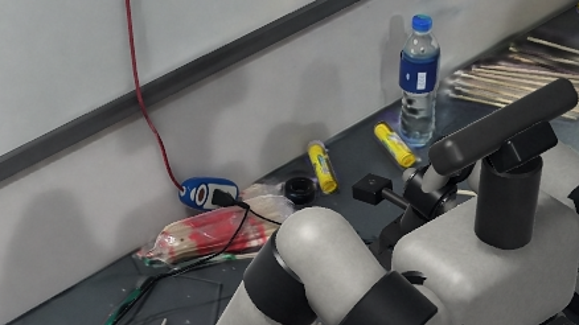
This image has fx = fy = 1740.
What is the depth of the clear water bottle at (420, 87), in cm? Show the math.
Actual size ≈ 6.0 cm
Edges: (400, 87), (437, 87)
Size in the image = 437 - 400 = 37 px
Depth = focal length · actual size / size in the image = 1740 · 6.0 / 37 = 282.2 cm
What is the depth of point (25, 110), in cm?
239.6
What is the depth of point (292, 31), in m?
2.714
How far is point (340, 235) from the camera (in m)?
1.705
